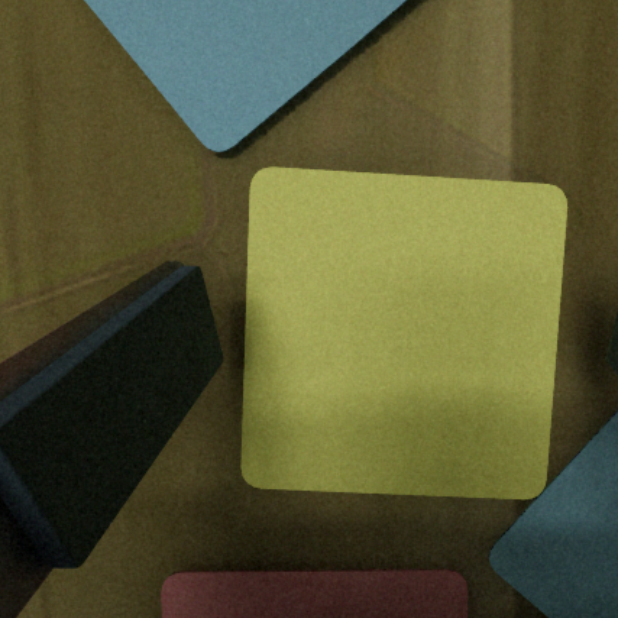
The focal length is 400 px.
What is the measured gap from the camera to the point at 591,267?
85 millimetres

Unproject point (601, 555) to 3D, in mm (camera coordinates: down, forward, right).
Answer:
(62, 87, 74)

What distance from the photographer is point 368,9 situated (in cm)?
9.1

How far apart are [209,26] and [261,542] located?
12.5 centimetres

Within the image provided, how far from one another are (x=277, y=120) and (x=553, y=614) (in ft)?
0.463

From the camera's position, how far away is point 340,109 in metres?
0.097

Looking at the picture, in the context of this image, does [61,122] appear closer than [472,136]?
No

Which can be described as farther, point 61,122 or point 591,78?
point 61,122

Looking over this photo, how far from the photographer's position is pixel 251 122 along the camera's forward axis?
0.324 ft

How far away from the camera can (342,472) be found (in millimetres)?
101

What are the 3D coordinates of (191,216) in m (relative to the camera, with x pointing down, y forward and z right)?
(-0.022, 0.107, -0.025)

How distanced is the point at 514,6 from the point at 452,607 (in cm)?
14.9

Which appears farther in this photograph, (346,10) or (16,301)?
(16,301)

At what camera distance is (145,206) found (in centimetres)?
10.9

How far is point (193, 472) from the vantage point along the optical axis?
0.111 meters

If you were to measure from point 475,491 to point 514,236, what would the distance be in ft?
0.209

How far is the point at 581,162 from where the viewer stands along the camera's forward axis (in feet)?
0.278
